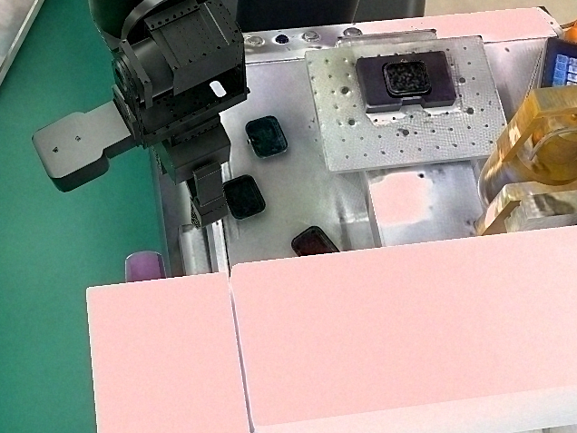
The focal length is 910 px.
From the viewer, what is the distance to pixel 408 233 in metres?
0.945

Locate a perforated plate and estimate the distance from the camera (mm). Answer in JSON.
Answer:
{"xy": [345, 105], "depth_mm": 982}

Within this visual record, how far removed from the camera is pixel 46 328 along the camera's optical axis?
0.856 metres

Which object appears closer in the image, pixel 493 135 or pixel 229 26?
pixel 229 26

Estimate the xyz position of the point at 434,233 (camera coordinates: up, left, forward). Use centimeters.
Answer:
(-1.8, -14.9, 94.8)

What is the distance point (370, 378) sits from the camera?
51.9 centimetres

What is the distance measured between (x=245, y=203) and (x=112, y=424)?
491 mm

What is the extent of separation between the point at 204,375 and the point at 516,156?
1.195 feet

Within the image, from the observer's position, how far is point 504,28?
43.63 inches

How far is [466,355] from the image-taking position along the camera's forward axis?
20.90 inches

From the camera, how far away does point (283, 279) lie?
536 mm

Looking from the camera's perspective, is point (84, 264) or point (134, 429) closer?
point (134, 429)

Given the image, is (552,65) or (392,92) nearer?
(392,92)

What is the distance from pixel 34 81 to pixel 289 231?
1.036 ft

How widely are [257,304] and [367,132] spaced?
477mm

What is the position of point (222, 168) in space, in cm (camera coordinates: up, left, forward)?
(5.2, 7.1, 98.4)

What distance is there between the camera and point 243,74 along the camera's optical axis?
0.722 meters

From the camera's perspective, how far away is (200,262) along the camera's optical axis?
102.1 centimetres
